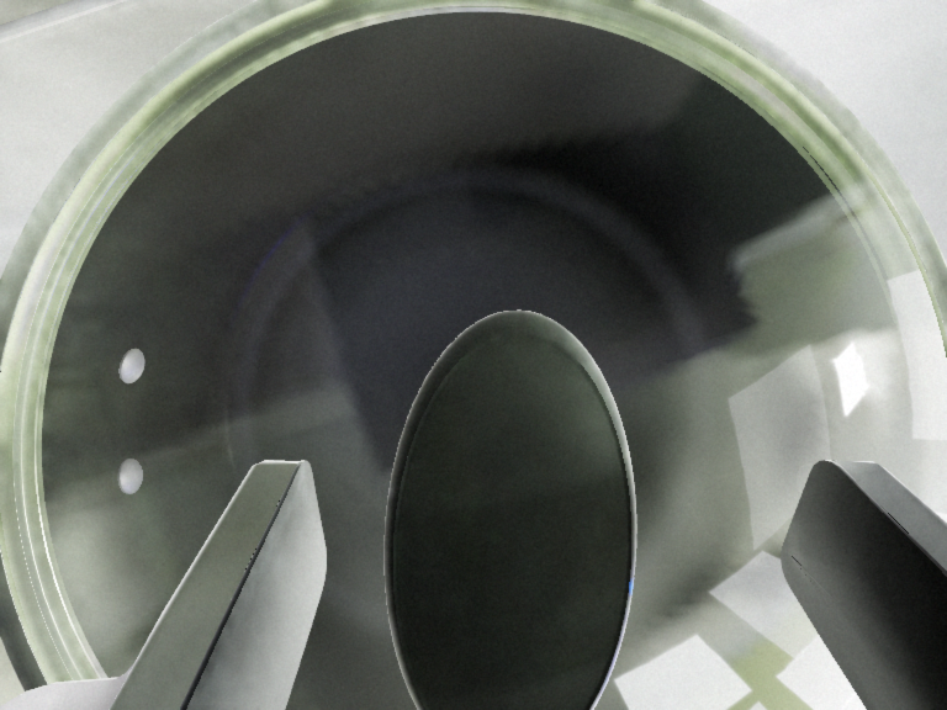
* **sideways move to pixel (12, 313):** 0.112 meters left.
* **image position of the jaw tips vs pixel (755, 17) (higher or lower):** Lower.
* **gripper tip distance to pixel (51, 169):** 0.234 meters.
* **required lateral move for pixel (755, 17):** Right.
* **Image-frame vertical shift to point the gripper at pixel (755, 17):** Up.
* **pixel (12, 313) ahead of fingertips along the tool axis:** 0.044 meters.
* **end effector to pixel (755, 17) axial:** 0.228 meters.
